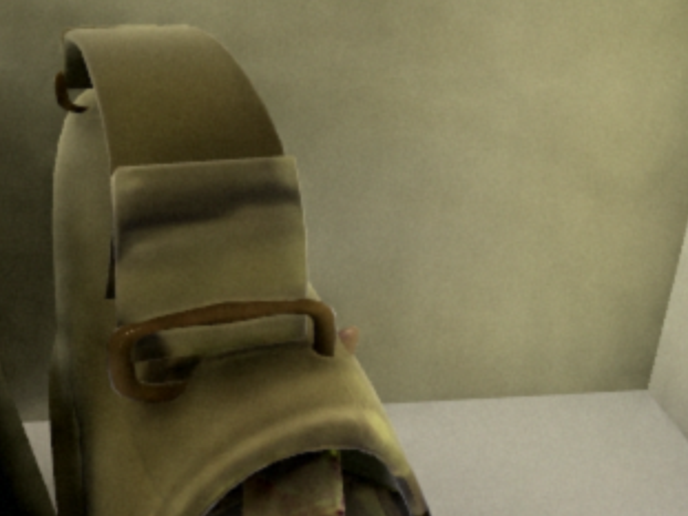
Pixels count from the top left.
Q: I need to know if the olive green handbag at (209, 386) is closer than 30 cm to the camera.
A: Yes.
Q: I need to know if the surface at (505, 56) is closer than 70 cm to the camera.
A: Yes.
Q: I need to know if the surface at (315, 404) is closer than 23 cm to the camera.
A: Yes.
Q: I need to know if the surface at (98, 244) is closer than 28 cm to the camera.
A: Yes.
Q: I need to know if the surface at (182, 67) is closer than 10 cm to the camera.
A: No.
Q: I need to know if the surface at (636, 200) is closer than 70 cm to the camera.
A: Yes.
